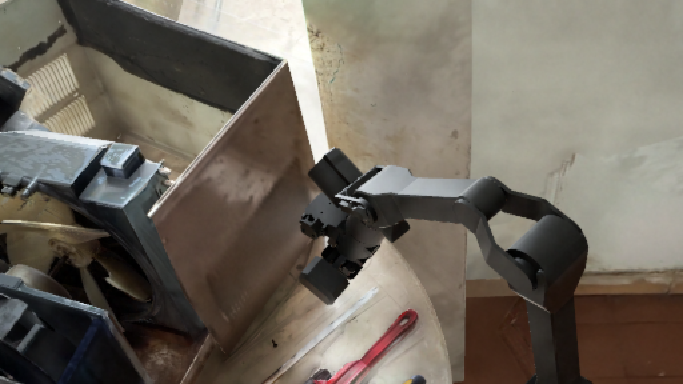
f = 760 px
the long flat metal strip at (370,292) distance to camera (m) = 1.183
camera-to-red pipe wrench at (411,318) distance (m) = 1.133
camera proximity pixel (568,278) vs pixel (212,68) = pixel (568,278)
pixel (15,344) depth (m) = 1.006
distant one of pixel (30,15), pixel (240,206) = pixel (30,15)
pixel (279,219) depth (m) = 1.132
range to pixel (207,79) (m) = 1.140
